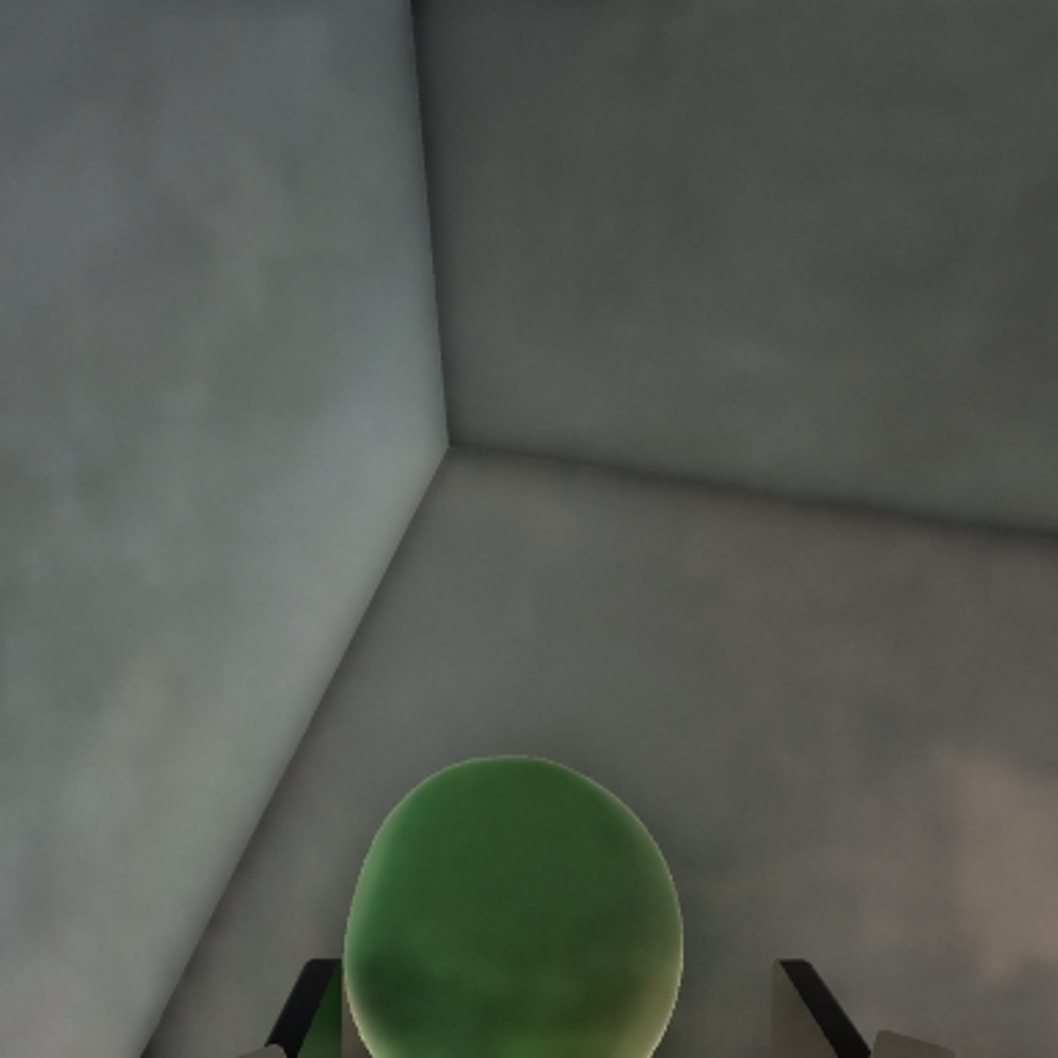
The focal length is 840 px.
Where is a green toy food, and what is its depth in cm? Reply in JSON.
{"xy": [544, 962], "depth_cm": 14.6}
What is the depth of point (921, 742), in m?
0.237
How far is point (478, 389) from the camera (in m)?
0.316
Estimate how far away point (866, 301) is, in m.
0.256
